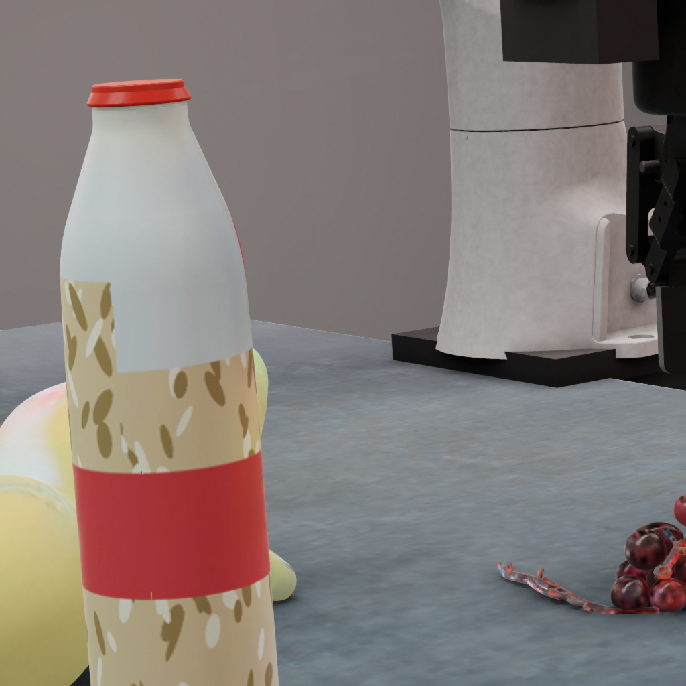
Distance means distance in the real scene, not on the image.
I'm wondering how far the spot at (633,238) is from the spot at (362,589). A rough figure will do.
About 19 centimeters
need distance the spot at (197,232) to the spot at (178,352)
A rough figure will do.
About 3 centimeters
Estimate how far from the lens the spot at (197,232) is. A rough figure will do.
About 71 centimeters
please estimate depth for the spot at (362,589)
A rough figure will do.
About 106 centimeters
distance from camera to the spot at (588,254)? A rough figure will do.
About 154 centimeters
